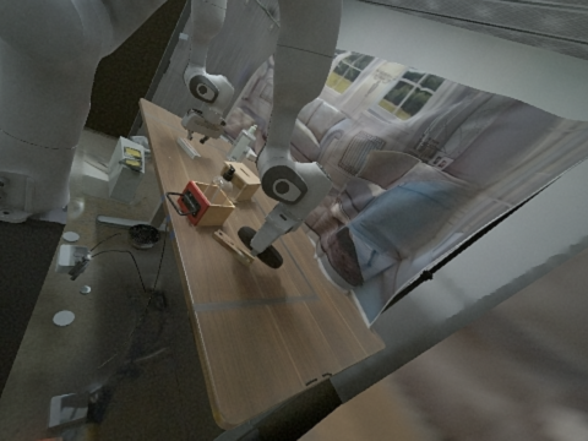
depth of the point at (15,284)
Roughly 19.5 inches.
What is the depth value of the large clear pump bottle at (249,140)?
Roughly 52.3 inches.
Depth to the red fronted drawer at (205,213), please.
Roughly 28.2 inches.
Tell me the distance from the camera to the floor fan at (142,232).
Roughly 63.0 inches.
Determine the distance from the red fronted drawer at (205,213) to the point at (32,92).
Roughly 17.2 inches.
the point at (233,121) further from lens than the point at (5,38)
Yes.
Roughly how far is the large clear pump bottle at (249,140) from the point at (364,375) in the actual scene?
Roughly 68.5 inches.
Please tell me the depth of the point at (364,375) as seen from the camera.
Roughly 67.6 inches.
